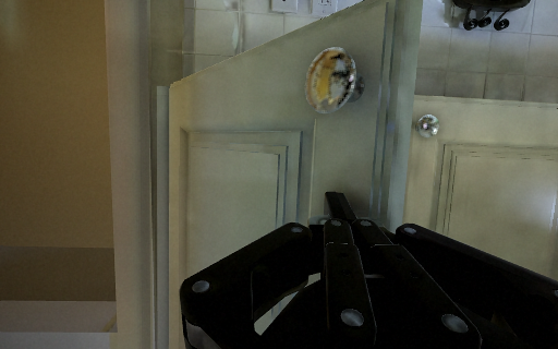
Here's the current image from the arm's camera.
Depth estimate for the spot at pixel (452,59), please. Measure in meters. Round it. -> 0.75 m.
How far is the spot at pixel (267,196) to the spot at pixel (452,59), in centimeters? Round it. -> 78 cm.
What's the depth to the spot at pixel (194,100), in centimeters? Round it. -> 35 cm.
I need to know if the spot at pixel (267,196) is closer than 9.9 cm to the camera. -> No.
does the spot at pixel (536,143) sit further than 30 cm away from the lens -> Yes.
